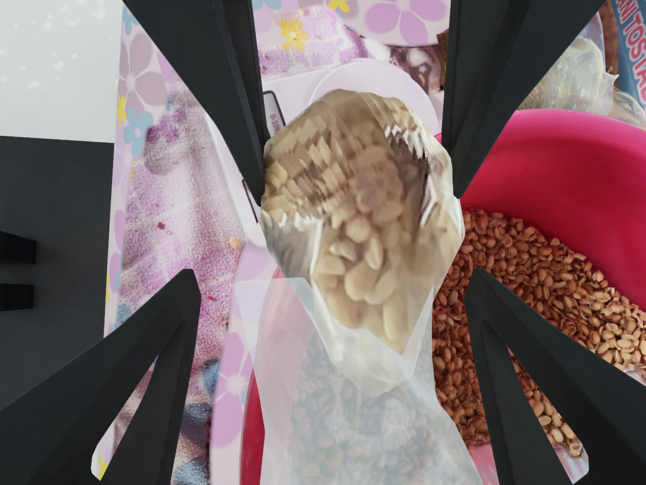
From the fingertips, the distance to the point at (316, 128) comes to 4.7 centimetres.
From the fingertips, the distance to the point at (303, 126) comes to 4.8 centimetres.
From the fingertips, the distance to the point at (189, 15) comes to 8.0 centimetres.
